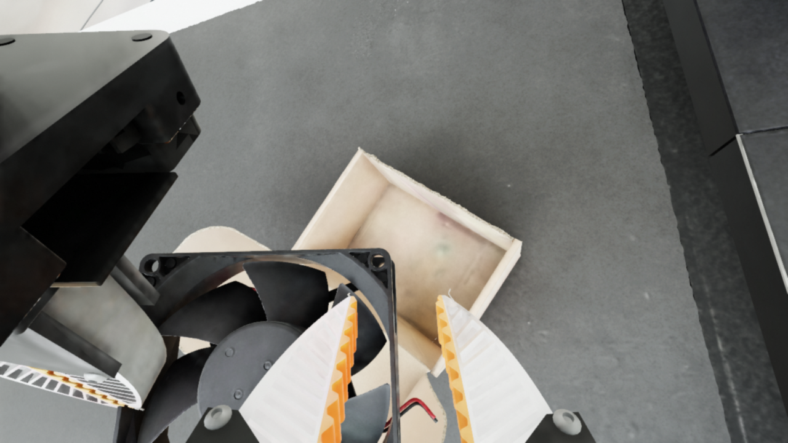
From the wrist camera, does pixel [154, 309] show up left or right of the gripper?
Left
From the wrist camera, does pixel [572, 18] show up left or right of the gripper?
Right
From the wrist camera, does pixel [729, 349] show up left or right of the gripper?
Right
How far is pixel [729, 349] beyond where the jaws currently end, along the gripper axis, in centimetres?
12.8 cm
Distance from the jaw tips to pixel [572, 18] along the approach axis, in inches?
14.2 in
